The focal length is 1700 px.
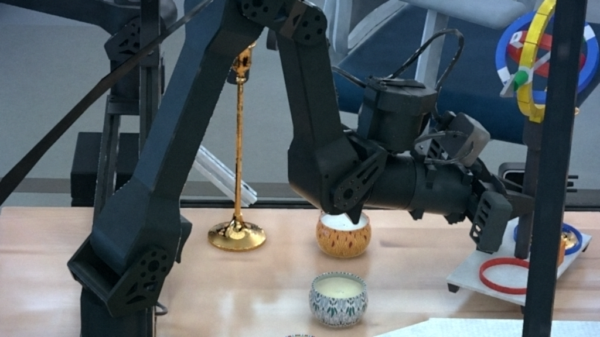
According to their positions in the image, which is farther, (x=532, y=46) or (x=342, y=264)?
(x=342, y=264)

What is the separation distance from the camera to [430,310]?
1791mm

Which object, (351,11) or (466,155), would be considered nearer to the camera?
(466,155)

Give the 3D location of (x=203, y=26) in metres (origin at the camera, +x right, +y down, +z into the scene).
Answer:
(-0.088, -0.129, 1.540)

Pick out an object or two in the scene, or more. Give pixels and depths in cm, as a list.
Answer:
- gold candle holder (234,231): 189.9 cm

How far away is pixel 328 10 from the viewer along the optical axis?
133.80 inches

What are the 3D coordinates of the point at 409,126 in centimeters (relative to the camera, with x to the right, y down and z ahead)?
(11.0, -4.2, 170.6)

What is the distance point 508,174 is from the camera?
1.981 metres

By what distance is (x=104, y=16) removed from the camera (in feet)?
6.937

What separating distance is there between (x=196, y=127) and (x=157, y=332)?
0.883ft

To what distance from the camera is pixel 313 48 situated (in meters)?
1.607

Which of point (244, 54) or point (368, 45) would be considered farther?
point (368, 45)

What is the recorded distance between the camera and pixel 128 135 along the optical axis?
215.5 cm

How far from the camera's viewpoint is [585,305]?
1.813 meters

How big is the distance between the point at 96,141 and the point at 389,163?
0.538 meters

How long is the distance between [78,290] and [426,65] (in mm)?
1351

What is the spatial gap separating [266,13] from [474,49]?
6.008 feet

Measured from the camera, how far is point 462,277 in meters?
1.792
